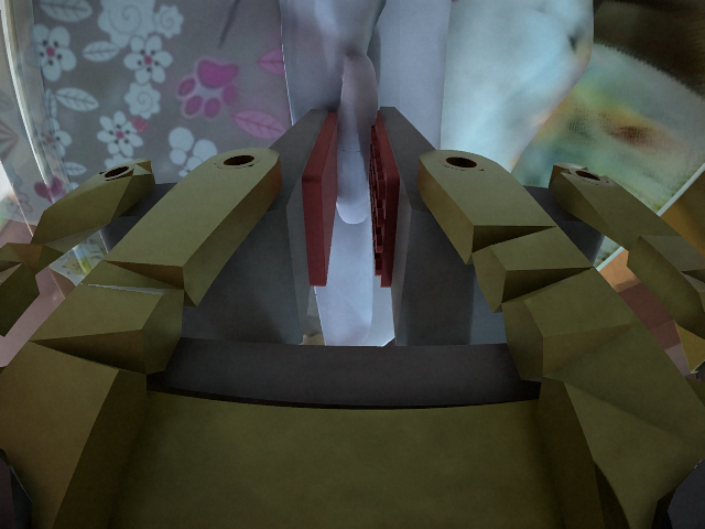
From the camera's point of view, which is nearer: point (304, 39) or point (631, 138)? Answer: point (304, 39)
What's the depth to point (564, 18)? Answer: about 0.102 meters
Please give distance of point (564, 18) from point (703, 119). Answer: about 0.070 meters
